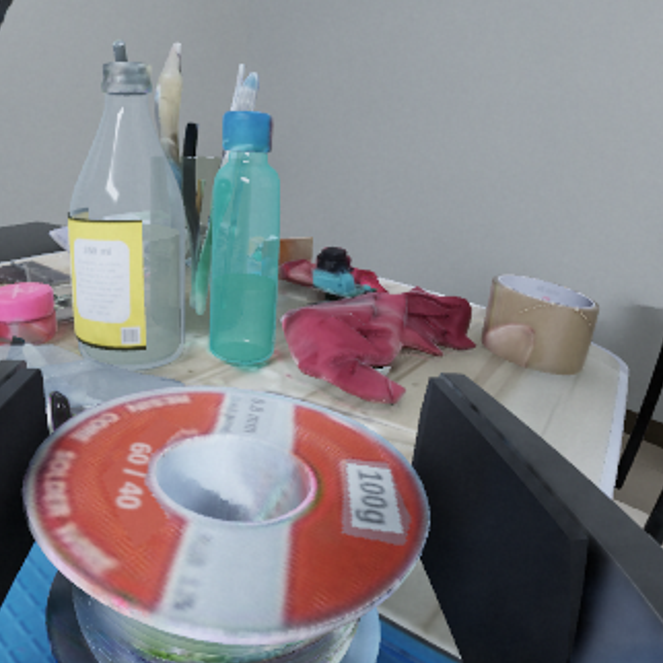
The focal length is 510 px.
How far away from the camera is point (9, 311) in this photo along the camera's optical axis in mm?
271

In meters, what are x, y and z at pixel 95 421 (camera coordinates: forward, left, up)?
(0.071, 0.035, -0.013)

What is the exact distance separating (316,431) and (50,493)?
4.2 cm

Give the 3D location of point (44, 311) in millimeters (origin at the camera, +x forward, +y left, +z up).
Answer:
(287, 179, 15)

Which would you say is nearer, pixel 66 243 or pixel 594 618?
pixel 594 618

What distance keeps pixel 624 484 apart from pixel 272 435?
6.305 ft

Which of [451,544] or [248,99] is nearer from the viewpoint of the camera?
[451,544]

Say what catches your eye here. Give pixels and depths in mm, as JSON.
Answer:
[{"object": "brown tape roll", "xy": [521, 328], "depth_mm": 356}, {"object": "solder wire spool", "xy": [180, 647], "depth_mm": 49}, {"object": "red cloth", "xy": [340, 340], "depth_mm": 293}]

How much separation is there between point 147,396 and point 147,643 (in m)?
0.042

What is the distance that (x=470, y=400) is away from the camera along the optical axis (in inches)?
2.61

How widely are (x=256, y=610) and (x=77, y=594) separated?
0.031 m

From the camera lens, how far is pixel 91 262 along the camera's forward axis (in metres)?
0.245

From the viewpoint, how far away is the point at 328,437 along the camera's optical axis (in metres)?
0.080

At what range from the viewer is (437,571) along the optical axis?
2.48 inches

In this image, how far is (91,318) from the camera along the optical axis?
0.255 meters

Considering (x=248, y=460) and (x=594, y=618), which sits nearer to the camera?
(x=594, y=618)

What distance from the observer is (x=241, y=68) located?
0.299 meters

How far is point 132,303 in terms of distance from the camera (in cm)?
25.5
